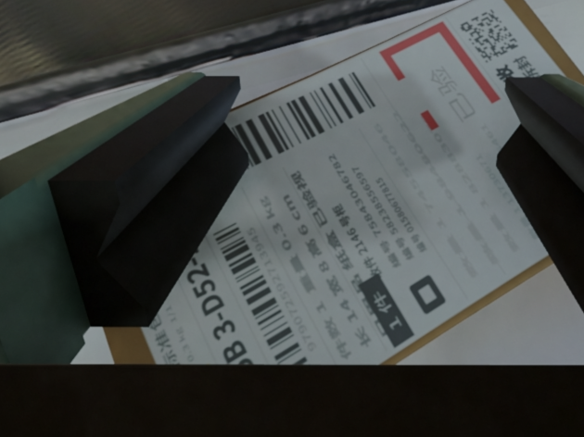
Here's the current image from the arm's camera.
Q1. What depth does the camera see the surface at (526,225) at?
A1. The camera is 10.8 cm from the surface at (526,225).

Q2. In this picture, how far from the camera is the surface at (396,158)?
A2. Estimated at 11.6 cm.

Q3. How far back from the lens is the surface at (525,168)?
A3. Close to 8.0 cm.

